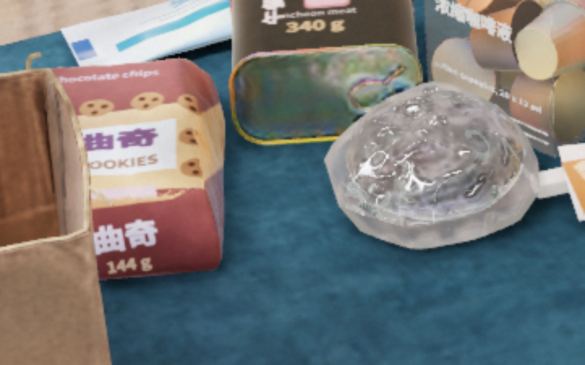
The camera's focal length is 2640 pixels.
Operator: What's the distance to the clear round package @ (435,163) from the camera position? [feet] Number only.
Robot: 3.9
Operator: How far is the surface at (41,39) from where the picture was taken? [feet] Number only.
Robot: 4.6
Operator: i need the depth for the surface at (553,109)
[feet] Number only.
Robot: 4.1
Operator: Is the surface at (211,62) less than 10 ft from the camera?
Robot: Yes
